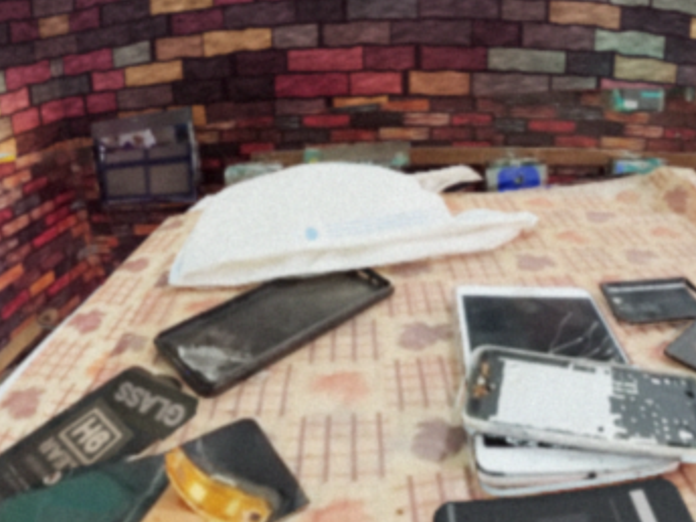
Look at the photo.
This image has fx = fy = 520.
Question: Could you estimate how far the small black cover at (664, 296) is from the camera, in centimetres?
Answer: 35.8 centimetres

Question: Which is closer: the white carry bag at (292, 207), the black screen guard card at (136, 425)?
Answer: the black screen guard card

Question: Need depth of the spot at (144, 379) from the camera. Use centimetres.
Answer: 31.9 centimetres

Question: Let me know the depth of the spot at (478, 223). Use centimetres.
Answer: 48.2 centimetres

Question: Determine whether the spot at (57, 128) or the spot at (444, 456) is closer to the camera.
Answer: the spot at (444, 456)

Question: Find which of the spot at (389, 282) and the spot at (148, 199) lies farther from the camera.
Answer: the spot at (148, 199)

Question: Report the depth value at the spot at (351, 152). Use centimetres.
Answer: 86.5 centimetres

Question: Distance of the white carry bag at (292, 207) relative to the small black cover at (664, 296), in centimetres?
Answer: 35.1 centimetres

